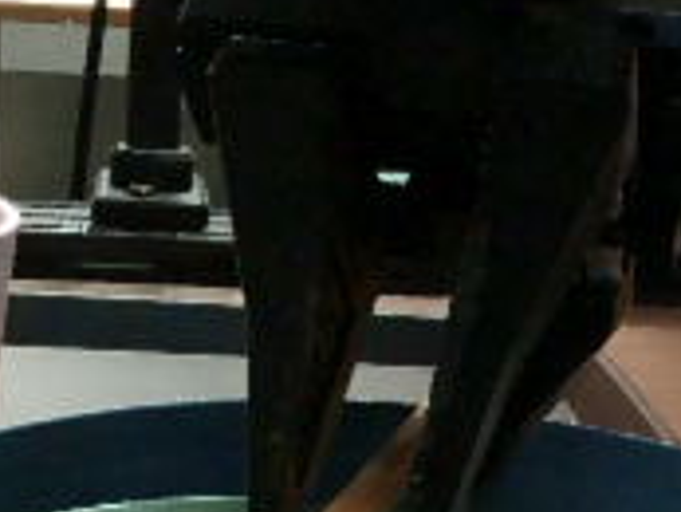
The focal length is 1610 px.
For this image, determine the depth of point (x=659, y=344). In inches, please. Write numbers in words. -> Twenty-four inches
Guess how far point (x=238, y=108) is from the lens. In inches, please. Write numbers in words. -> Ten inches
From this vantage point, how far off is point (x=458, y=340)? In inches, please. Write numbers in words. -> Nine inches
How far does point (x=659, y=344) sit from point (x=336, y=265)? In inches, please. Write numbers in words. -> Fourteen inches
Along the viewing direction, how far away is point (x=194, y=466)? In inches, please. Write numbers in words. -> Twelve inches
